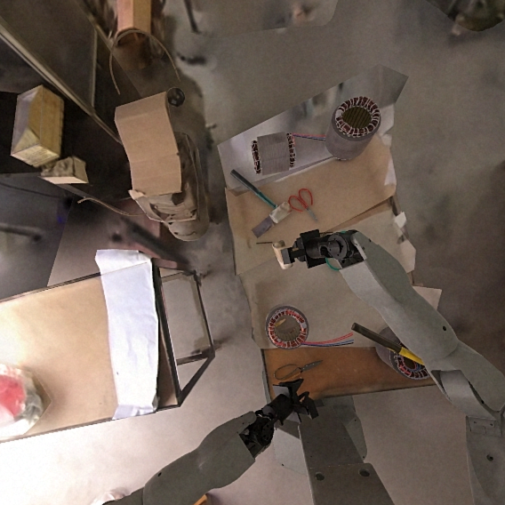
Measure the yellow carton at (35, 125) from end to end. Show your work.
Actual size ≈ 34.3 cm
Endpoints: (34, 163), (37, 87)
Size in the image = sqrt((37 - 34)^2 + (163 - 87)^2) = 76 px
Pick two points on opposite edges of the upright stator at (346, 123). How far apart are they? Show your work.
Actual size ≈ 16.1 cm
Endpoints: (332, 115), (371, 139)
Size in the image = sqrt((371 - 332)^2 + (139 - 115)^2) = 46 px
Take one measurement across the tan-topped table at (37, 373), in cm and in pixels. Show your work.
Actual size ≈ 62.8 cm
Endpoints: (21, 293), (50, 433)
Size in the image = sqrt((50 - 21)^2 + (433 - 293)^2) = 143 px
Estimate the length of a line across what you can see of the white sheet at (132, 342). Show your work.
Actual size ≈ 69.2 cm
Endpoints: (122, 250), (140, 416)
Size in the image = sqrt((140 - 122)^2 + (416 - 250)^2) = 167 px
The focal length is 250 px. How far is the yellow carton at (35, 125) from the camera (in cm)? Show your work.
Distance = focal length * actual size / size in the image = 250 * 34.3 / 76 = 112.8 cm
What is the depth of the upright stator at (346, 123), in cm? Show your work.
Distance = focal length * actual size / size in the image = 250 * 16.1 / 46 = 87.5 cm
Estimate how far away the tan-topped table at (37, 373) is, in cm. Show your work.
Distance = focal length * actual size / size in the image = 250 * 62.8 / 143 = 109.8 cm
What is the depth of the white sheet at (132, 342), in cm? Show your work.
Distance = focal length * actual size / size in the image = 250 * 69.2 / 167 = 103.6 cm
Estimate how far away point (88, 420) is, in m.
1.048
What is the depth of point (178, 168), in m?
1.250
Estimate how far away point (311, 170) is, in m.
1.022
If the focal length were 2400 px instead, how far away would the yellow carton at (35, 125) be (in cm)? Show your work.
Distance = focal length * actual size / size in the image = 2400 * 34.3 / 76 = 1083.2 cm
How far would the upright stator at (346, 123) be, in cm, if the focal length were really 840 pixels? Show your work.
Distance = focal length * actual size / size in the image = 840 * 16.1 / 46 = 294.0 cm
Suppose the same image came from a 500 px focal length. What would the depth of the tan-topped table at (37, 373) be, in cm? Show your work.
Distance = focal length * actual size / size in the image = 500 * 62.8 / 143 = 219.6 cm
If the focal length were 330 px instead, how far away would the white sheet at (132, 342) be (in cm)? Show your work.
Distance = focal length * actual size / size in the image = 330 * 69.2 / 167 = 136.7 cm
